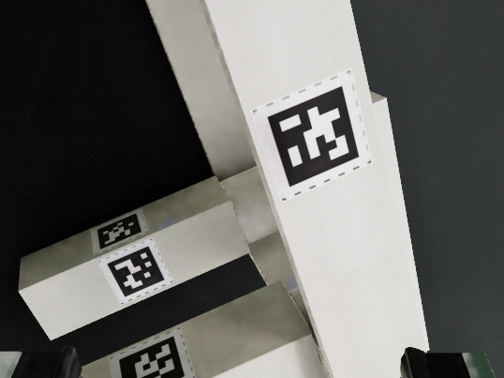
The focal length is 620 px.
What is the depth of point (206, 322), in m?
0.208
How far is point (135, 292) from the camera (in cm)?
28.2
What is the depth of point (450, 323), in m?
0.428
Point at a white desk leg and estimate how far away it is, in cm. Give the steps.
Position in the image: (177, 237)
Endpoints: (26, 303), (235, 213)
Size in pixels = sqrt((235 - 26)**2 + (303 - 213)**2) = 228 px
True size ~ 10.0 cm
Depth = focal length * true size / size in pixels = 620 * 10.0 / 228 = 27.2 cm
